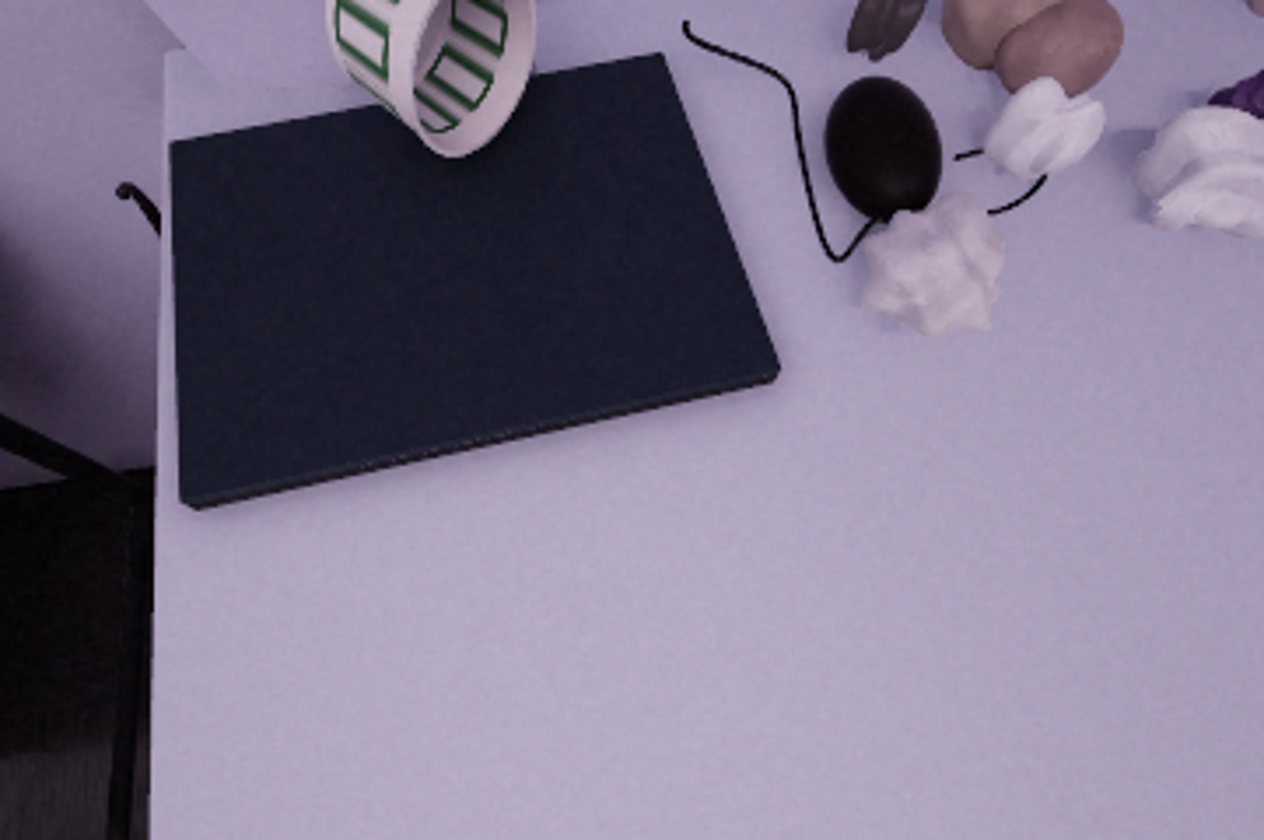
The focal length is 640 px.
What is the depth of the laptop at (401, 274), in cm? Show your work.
Physical size: about 30.4 cm
Edge pixels: (175, 324), (720, 204)
Apparent size = sqrt((720 - 175)^2 + (324 - 204)^2) = 558 px
Depth = focal length * physical size / apparent size = 640 * 30.4 / 558 = 34.9 cm
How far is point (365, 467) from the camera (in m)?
0.320
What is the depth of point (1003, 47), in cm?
39.0
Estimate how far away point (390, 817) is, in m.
0.278
